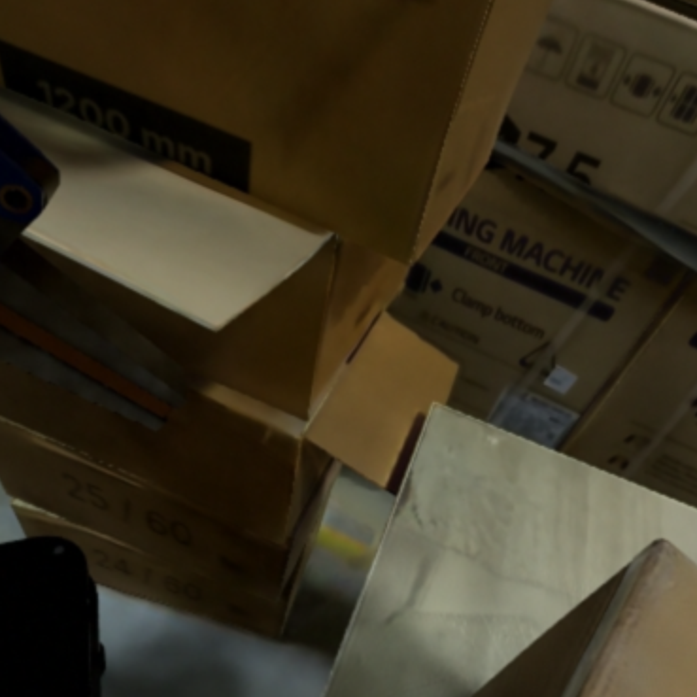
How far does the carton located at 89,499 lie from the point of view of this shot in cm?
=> 89.8
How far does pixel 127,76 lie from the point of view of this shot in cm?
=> 44.3
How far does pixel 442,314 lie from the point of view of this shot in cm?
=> 97.3
